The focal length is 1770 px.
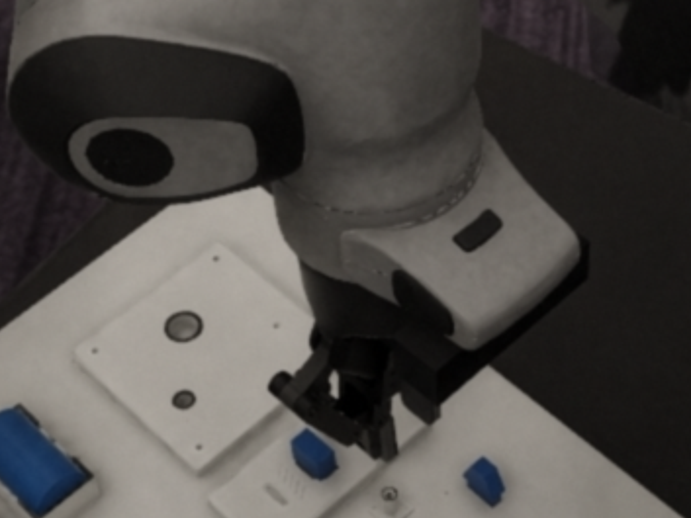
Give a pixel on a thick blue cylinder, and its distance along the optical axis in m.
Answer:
(8,432), 0.925 m

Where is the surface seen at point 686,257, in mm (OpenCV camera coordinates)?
(195, -1, 1018)

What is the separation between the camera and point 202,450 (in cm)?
93.9

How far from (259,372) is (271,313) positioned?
40mm

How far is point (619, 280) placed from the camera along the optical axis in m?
1.011

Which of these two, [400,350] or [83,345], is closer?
[400,350]

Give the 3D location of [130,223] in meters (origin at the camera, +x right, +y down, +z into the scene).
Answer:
(-0.130, -0.021, 1.060)

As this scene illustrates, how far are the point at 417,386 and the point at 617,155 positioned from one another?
394mm

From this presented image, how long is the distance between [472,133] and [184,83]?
0.129 m

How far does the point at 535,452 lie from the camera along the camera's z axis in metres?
0.936

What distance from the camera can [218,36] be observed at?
2.040ft

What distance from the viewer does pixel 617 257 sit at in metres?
1.021

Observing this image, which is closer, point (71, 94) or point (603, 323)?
point (71, 94)

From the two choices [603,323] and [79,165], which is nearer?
[79,165]

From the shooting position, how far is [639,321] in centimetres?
99.2

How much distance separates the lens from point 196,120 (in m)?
0.627

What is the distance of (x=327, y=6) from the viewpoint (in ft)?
1.991

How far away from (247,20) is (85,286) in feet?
1.429
